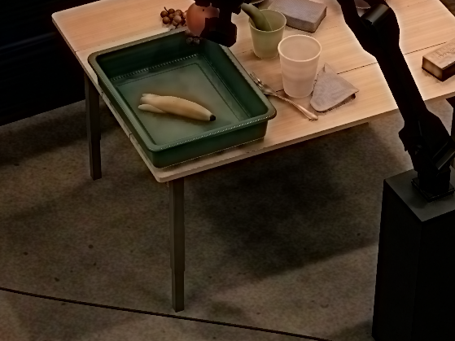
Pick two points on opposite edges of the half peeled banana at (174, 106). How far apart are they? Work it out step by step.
Actual size ≈ 15.3 cm
Edge pixels: (140, 100), (211, 113)
Apparent size = sqrt((211 - 140)^2 + (113 - 100)^2) = 72 px
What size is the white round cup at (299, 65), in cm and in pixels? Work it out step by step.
Actual size ≈ 12.9 cm
Edge pixels: (299, 34), (299, 97)
Apparent size = 97 - 34 = 63 px
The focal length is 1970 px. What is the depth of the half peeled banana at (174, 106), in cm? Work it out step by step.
Distance = focal length * actual size / apparent size = 1970 * 15.3 / 72 = 418.6 cm
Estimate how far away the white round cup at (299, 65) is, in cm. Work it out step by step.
Distance = focal length * actual size / apparent size = 1970 * 12.9 / 63 = 403.4 cm
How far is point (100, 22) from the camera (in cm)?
427.3
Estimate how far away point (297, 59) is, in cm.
409.4
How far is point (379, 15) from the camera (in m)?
3.694
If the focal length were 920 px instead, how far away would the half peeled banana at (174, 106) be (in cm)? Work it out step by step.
Distance = focal length * actual size / apparent size = 920 * 15.3 / 72 = 195.5 cm
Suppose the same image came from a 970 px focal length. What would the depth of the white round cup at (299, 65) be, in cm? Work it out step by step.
Distance = focal length * actual size / apparent size = 970 * 12.9 / 63 = 198.6 cm
